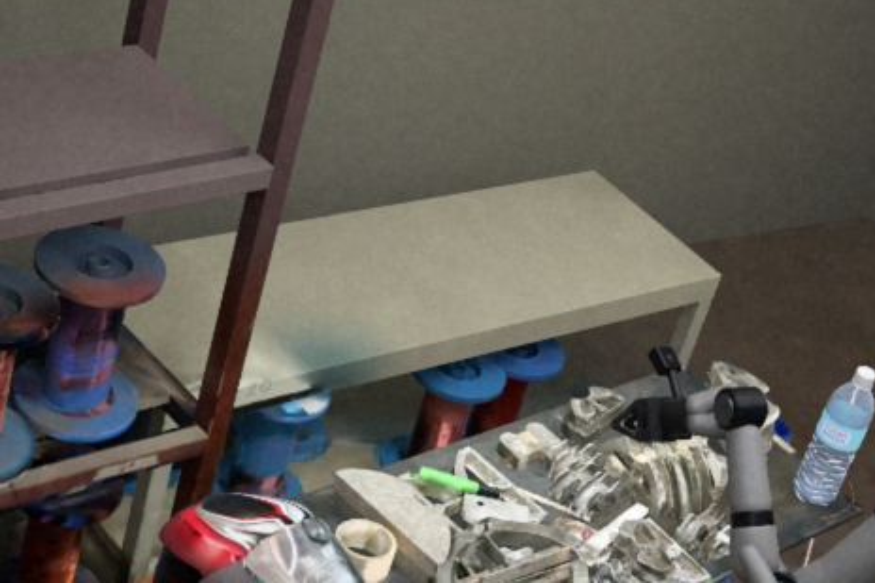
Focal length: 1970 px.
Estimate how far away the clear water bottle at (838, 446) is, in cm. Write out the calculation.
True size ≈ 7.4 cm
Edge pixels: (813, 434), (853, 454)
Size in pixels = √((853 − 813)² + (454 − 434)²) = 45 px
Distance from the camera = focal length × true size / size in pixels = 1970 × 7.4 / 45 = 324.0 cm
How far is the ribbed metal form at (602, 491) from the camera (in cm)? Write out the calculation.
True size ≈ 9.5 cm
Edge pixels: (569, 506), (622, 483)
Size in pixels = √((622 − 569)² + (506 − 483)²) = 58 px
Distance from the camera = focal length × true size / size in pixels = 1970 × 9.5 / 58 = 322.7 cm
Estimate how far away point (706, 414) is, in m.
2.950
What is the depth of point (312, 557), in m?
2.694
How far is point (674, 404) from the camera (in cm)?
296.7
